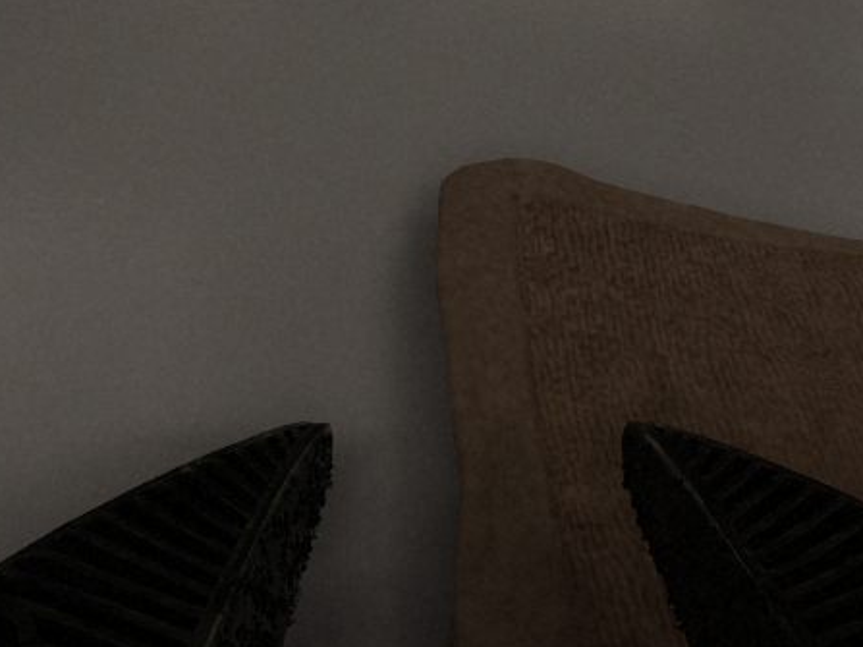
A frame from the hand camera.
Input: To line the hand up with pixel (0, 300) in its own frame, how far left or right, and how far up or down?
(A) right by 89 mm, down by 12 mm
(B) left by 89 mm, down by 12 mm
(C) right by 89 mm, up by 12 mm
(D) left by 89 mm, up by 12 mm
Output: (D) left by 89 mm, up by 12 mm
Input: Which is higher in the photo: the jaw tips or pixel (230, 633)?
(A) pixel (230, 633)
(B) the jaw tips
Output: (B) the jaw tips
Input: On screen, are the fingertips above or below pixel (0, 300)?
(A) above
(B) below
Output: (B) below
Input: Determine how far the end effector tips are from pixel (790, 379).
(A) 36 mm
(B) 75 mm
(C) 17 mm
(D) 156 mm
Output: (B) 75 mm
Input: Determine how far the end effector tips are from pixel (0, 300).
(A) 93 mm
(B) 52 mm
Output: (A) 93 mm
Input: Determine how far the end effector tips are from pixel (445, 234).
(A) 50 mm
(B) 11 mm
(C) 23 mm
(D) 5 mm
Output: (A) 50 mm
